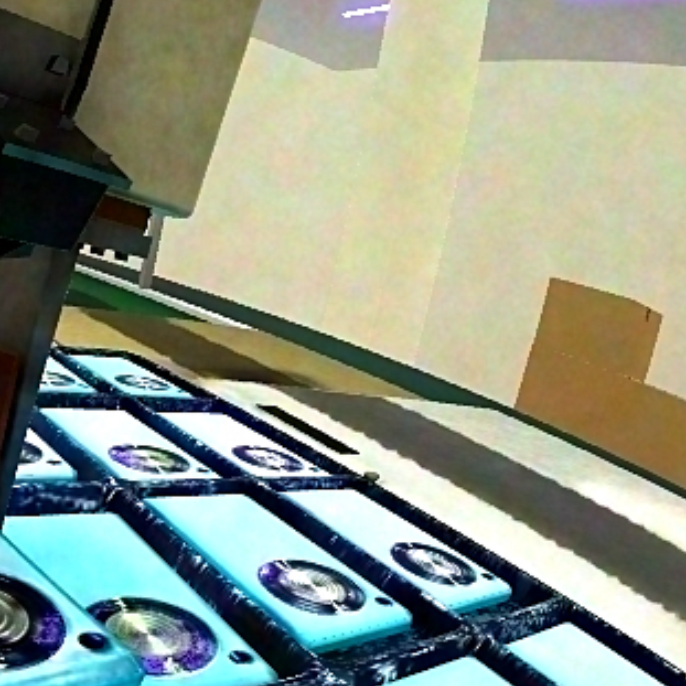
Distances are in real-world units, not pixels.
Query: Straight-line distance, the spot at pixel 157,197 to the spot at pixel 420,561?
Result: 7.1 inches
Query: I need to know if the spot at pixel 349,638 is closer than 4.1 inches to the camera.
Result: no
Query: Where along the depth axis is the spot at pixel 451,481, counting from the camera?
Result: 21.0 inches
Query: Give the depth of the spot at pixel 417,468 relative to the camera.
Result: 21.4 inches
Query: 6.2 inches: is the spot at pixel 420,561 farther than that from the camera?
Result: yes
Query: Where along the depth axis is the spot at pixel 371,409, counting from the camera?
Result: 29.2 inches
